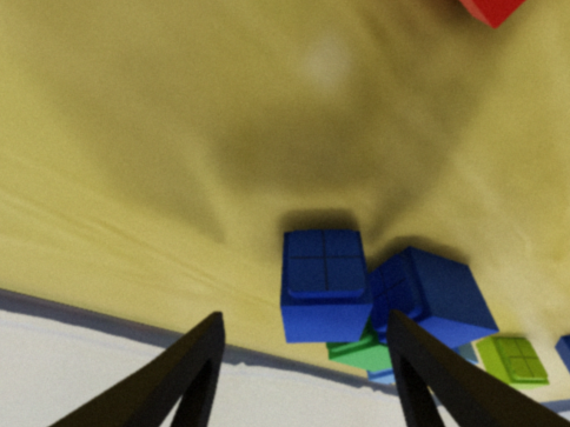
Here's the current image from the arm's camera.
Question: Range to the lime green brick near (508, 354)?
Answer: It's about 7.4 in away.

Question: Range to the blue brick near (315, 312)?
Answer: It's about 3.8 in away.

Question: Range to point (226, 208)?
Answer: It's about 4.2 in away.

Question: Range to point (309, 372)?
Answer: It's about 10.9 in away.

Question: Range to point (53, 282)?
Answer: It's about 6.1 in away.

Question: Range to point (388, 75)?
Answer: It's about 2.6 in away.

